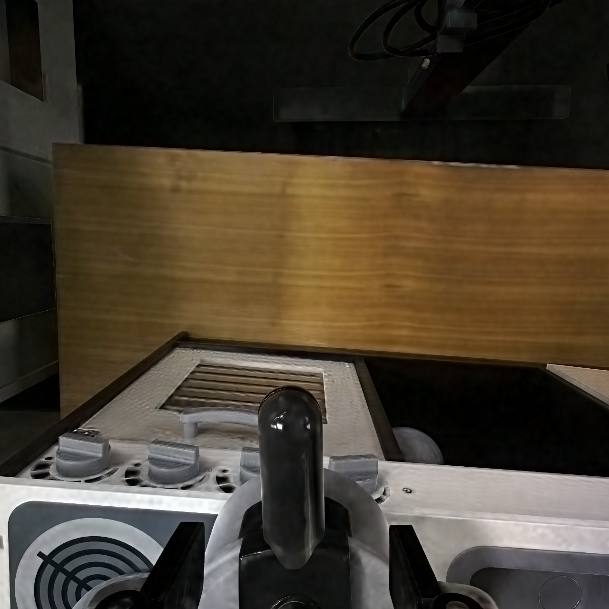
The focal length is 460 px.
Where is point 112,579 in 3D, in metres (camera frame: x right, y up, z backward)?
(-0.127, -0.182, -0.303)

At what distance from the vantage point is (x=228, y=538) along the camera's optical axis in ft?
0.785

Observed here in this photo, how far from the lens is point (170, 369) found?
621 mm

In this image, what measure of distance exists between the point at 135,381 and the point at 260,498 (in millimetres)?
356

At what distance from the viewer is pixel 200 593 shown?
13.5 centimetres

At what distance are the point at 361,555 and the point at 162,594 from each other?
13.1 centimetres

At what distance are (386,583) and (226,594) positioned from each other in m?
0.074

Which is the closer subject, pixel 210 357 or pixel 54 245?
pixel 210 357

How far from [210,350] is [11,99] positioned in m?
0.606

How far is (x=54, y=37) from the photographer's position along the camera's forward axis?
38.43 inches

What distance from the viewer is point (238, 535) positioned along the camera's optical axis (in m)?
0.235

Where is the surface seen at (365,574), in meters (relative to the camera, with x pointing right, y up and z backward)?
(0.028, -0.125, -0.211)

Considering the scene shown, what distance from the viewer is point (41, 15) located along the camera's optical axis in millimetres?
931

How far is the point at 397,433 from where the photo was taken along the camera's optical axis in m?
0.715

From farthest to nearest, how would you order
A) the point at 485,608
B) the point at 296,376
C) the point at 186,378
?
the point at 296,376 → the point at 186,378 → the point at 485,608

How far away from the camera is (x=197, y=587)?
13.0 cm

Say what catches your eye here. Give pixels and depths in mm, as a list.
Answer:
- fridge door (588, 382): 642 mm
- hob knob (174, 463): 351 mm

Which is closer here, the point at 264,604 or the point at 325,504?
the point at 264,604
